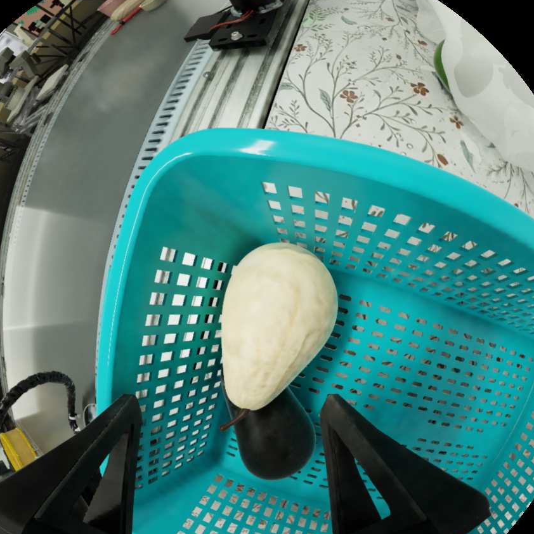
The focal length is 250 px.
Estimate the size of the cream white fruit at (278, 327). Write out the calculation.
Actual span ~ 7.7 cm
Endpoints: (277, 395), (281, 242)
Span in pixels = sqrt((281 - 277)**2 + (395 - 242)**2) = 153 px
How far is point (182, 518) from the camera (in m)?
0.133
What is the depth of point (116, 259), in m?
0.093
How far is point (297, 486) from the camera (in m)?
0.172
